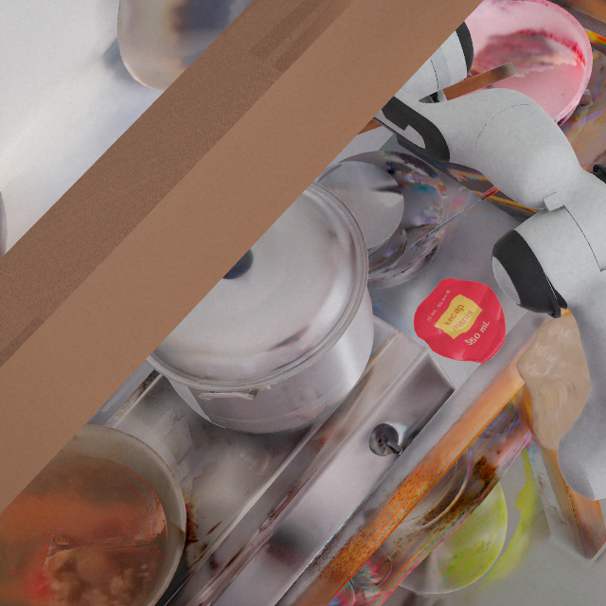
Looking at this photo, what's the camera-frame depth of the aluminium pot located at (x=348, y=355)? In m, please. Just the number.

3.44

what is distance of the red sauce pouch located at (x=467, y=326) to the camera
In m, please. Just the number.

3.69

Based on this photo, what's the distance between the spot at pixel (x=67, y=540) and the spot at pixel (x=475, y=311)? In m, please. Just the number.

0.72

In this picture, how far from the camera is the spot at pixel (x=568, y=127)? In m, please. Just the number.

3.74

